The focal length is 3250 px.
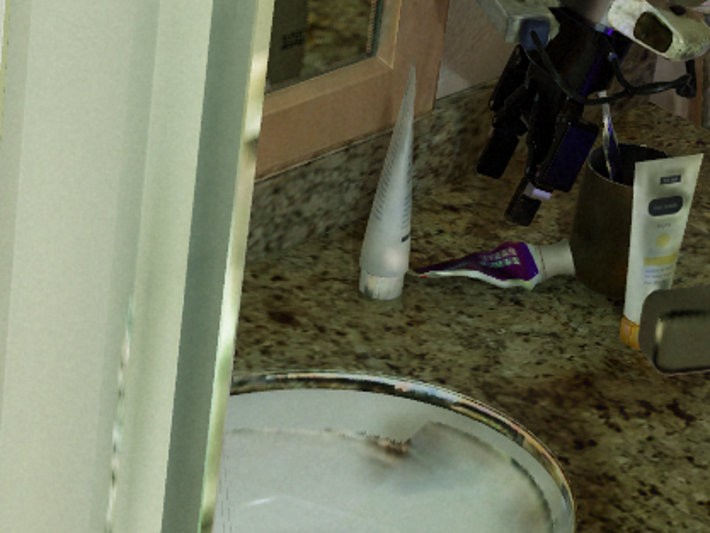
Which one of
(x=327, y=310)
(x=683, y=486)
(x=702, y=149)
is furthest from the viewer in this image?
(x=702, y=149)

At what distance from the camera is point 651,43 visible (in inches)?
95.42

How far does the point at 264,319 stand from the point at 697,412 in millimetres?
345

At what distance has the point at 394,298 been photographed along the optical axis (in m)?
2.601

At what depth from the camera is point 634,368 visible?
2549 mm

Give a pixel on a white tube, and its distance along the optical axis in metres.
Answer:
(646,259), 2.539 metres

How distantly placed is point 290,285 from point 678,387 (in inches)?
12.65

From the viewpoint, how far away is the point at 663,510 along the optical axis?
2.377 meters

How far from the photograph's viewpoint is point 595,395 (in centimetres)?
250.6

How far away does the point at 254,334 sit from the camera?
99.49 inches

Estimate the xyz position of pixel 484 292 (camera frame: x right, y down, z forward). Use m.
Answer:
(0.105, 0.021, 2.627)

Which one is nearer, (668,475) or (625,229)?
(668,475)

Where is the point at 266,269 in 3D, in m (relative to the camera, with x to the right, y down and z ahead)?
(-0.071, 0.003, 2.618)

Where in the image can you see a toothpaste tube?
(521,271)

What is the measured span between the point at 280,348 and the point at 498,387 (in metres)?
0.171

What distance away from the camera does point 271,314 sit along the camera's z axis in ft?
8.390

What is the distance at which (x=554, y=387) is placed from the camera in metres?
2.510

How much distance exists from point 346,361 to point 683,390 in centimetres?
26.4

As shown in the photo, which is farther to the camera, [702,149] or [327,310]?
[702,149]
